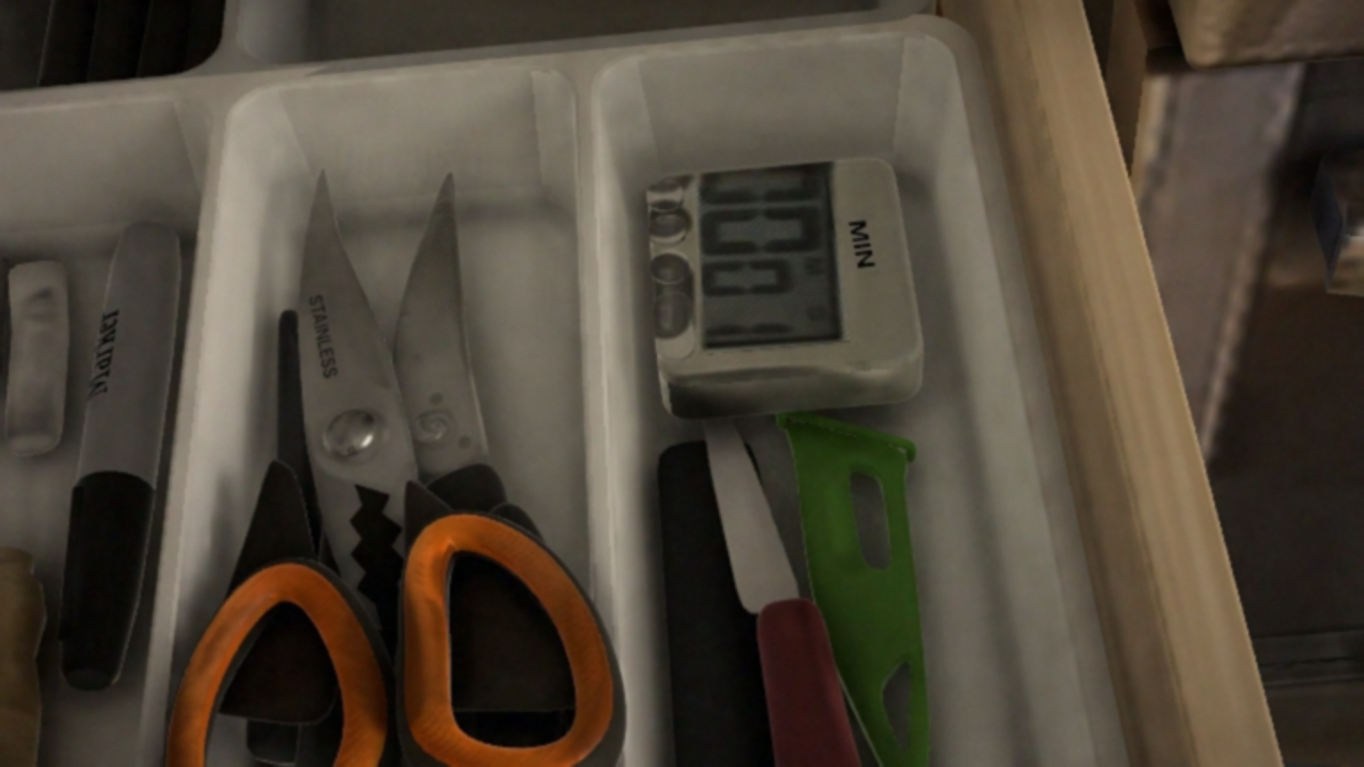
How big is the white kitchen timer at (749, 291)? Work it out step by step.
True span ≈ 6.3 cm
Edge pixels: (653, 300), (912, 277)
Span in the image = √((912 - 653)² + (300 - 277)²) = 260 px
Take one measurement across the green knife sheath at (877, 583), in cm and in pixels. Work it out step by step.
True span ≈ 2.4 cm
Edge pixels: (813, 597), (916, 576)
Span in the image = √((916 - 813)² + (597 - 576)²) = 105 px
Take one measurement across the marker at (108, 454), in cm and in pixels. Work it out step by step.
True span ≈ 1.9 cm
Edge pixels: (80, 450), (158, 461)
Span in the image = √((158 - 80)² + (461 - 450)²) = 79 px
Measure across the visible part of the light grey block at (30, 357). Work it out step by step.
True span ≈ 1.4 cm
Edge pixels: (10, 357), (67, 359)
Span in the image = √((67 - 10)² + (359 - 357)²) = 57 px
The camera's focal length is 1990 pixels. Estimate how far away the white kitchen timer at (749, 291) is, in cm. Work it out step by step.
Depth = focal length · true span / span in the image = 1990 · 6.3 / 260 = 48.2 cm
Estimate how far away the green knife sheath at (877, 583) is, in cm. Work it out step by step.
Depth = focal length · true span / span in the image = 1990 · 2.4 / 105 = 45.5 cm
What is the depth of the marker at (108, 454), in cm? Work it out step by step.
Depth = focal length · true span / span in the image = 1990 · 1.9 / 79 = 47.9 cm
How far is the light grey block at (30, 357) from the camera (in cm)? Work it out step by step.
Depth = focal length · true span / span in the image = 1990 · 1.4 / 57 = 48.9 cm
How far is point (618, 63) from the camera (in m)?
0.50
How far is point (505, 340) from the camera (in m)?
0.52
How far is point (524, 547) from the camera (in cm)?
41.0
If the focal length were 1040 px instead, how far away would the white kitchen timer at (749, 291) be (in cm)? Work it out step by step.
Depth = focal length · true span / span in the image = 1040 · 6.3 / 260 = 25.2 cm
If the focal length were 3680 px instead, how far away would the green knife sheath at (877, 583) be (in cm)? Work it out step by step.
Depth = focal length · true span / span in the image = 3680 · 2.4 / 105 = 84.1 cm
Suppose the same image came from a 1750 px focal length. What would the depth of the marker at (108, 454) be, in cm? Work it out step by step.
Depth = focal length · true span / span in the image = 1750 · 1.9 / 79 = 42.1 cm
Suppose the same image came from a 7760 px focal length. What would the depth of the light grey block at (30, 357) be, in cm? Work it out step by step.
Depth = focal length · true span / span in the image = 7760 · 1.4 / 57 = 190.6 cm
